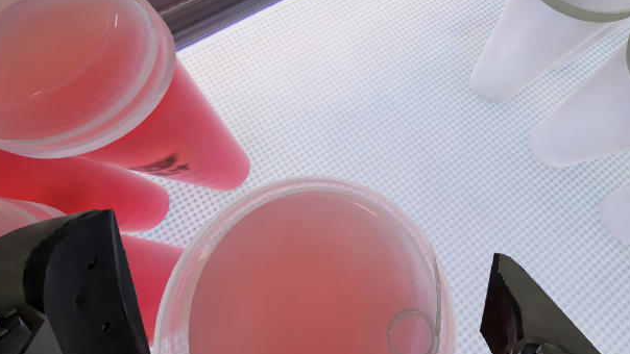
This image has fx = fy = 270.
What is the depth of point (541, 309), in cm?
6.1
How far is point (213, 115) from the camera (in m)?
0.19
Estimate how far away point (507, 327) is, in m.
0.07
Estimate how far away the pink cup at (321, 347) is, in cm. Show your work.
True size ≈ 8.4 cm
Edge pixels: (153, 347), (456, 347)
Apparent size = 456 − 153 = 303 px
Depth = focal length × true size / apparent size = 270 × 8.4 / 303 = 7.5 cm
